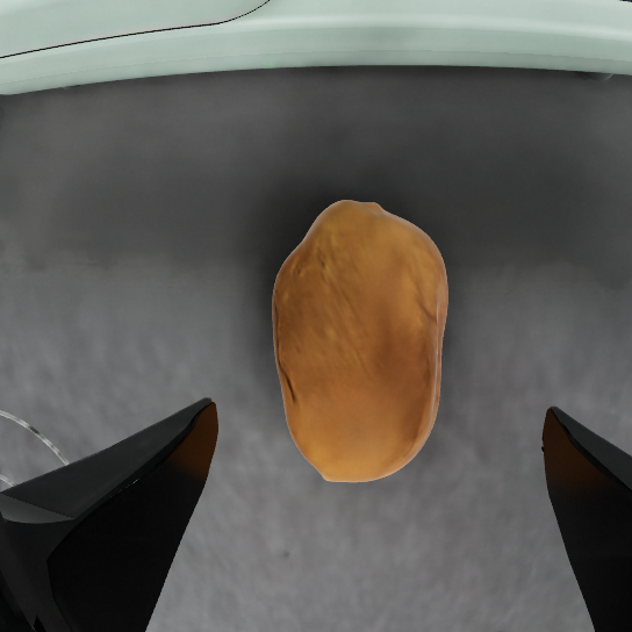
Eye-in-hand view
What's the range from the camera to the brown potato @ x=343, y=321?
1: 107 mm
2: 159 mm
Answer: 2
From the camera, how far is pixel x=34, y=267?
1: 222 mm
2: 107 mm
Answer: 1
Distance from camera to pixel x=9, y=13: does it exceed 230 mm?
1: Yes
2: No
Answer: 2
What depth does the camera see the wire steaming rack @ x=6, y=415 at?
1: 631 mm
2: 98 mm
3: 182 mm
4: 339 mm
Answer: 3
